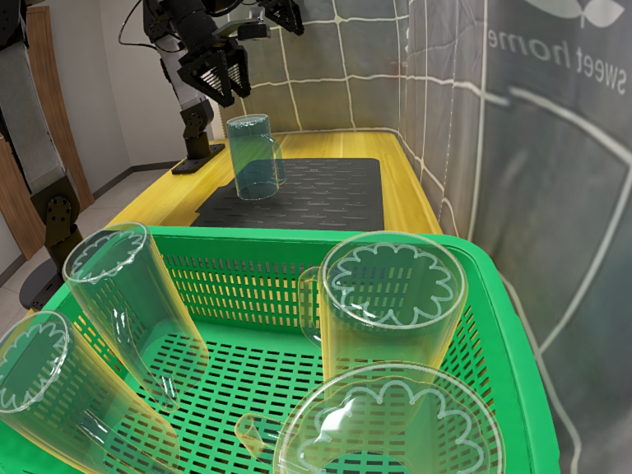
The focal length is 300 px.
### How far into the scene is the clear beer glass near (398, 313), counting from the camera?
The distance from the camera to the clear beer glass near (398, 313) is 115 millimeters.

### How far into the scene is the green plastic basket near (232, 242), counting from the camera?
The distance from the camera to the green plastic basket near (232, 242) is 242 millimeters.

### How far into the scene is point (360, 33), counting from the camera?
The distance from the camera to point (360, 33) is 661 millimeters.

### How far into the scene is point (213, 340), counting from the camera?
The distance from the camera to point (213, 340) is 265 millimeters.

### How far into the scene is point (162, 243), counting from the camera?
The distance from the camera to point (162, 243) is 255 millimeters.

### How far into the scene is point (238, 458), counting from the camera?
The distance from the camera to point (238, 458) is 171 millimeters.

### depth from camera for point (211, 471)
From the viewpoint of this photo, point (211, 471) is 160 millimeters away.

